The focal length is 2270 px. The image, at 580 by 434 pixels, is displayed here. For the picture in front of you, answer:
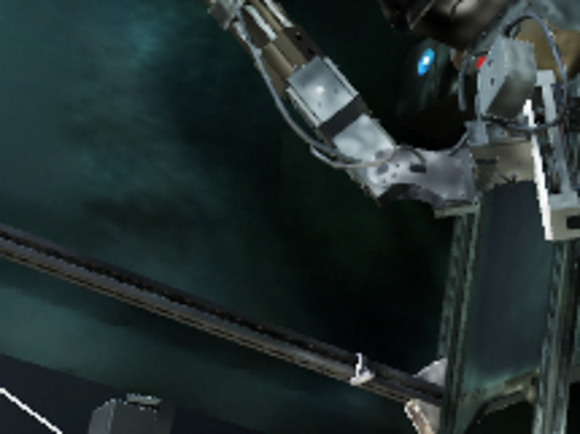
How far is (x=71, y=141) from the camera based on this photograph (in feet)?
6.26

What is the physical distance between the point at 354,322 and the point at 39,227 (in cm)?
30.9

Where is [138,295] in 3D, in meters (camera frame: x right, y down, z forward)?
(-0.125, 0.065, 1.883)

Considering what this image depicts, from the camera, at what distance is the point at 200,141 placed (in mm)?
1997

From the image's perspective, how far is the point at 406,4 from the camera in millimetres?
1986

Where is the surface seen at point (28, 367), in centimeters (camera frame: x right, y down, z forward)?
(-21.5, 12.4, 186.2)

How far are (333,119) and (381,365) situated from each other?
0.33 meters

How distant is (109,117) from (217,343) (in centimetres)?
21.6

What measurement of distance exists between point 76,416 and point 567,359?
0.41 m

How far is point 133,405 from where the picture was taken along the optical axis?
1.66 meters

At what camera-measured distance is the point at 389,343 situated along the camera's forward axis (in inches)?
79.88

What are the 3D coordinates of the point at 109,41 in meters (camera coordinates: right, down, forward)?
(-0.164, -0.159, 2.065)

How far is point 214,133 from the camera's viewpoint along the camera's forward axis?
2.01m

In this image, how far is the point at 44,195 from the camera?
74.10 inches

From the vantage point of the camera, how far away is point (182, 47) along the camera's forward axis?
6.909ft

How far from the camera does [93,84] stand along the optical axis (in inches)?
77.46
